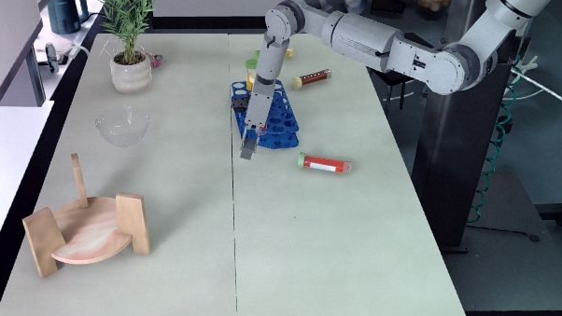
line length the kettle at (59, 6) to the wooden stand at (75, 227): 5.8ft
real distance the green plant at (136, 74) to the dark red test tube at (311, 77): 1.5ft
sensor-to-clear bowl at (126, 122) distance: 4.8ft
